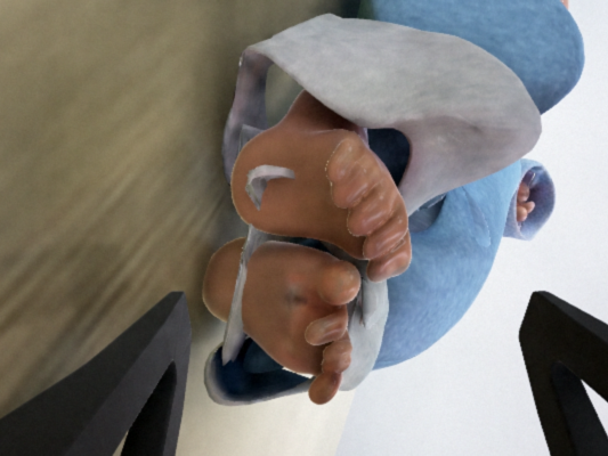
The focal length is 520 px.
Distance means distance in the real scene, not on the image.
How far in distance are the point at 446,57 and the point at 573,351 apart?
67mm

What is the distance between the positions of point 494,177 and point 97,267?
16.3 cm

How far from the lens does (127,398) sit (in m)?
0.076

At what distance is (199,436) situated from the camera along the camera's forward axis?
183mm

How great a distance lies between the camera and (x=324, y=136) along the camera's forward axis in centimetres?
11.6

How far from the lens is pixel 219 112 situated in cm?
13.9

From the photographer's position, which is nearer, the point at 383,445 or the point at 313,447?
the point at 313,447

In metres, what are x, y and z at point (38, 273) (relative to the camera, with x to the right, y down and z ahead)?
(-0.046, 0.008, 0.089)

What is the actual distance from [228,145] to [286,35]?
37mm

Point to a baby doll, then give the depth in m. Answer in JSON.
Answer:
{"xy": [405, 112], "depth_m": 0.110}

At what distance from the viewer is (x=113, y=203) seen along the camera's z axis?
0.342ft

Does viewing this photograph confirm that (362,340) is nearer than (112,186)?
No

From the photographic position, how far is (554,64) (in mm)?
141

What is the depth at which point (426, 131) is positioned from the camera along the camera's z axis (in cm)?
11.6

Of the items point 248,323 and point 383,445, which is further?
point 383,445

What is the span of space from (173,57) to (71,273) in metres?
0.051

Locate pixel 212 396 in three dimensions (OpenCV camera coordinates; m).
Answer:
(-0.026, 0.047, 0.145)

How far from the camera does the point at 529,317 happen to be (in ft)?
0.366
